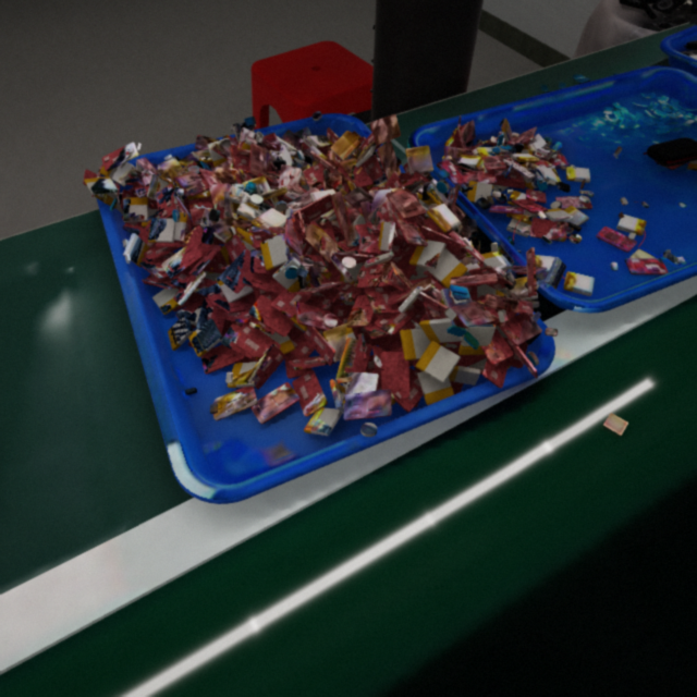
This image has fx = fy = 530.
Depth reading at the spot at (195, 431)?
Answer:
The spot at (195, 431) appears at a camera distance of 317 mm.
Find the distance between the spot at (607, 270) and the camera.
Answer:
The spot at (607, 270) lies at roughly 407 mm from the camera.
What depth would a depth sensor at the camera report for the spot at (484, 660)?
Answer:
The spot at (484, 660) is at a depth of 256 mm.
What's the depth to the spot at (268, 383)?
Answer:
From the viewpoint of this photo, the spot at (268, 383) is 343 mm away.
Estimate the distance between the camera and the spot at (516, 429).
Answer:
The distance between the lens and the spot at (516, 429) is 333 mm.
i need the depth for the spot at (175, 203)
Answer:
As far as I can tell, the spot at (175, 203) is 390 mm from the camera.
